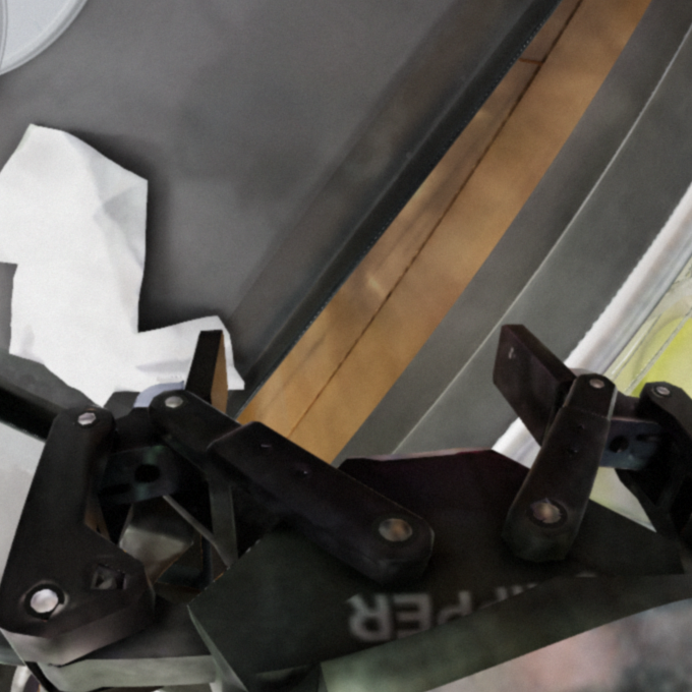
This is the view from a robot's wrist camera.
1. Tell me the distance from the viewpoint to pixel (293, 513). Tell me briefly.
Pixel (293, 513) appears at a camera distance of 7.8 centimeters.
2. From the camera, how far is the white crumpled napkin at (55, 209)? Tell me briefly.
The estimated depth of the white crumpled napkin at (55, 209) from the camera is 17.5 centimeters.
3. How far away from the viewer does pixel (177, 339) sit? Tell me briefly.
From where the picture was taken, pixel (177, 339) is about 23.4 centimeters away.
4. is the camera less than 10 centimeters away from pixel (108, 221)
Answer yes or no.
No.
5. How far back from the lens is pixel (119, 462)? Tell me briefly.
Pixel (119, 462) sits 10.0 centimeters from the camera.
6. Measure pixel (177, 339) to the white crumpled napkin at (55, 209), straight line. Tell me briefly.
The distance of pixel (177, 339) from the white crumpled napkin at (55, 209) is about 8.4 centimeters.
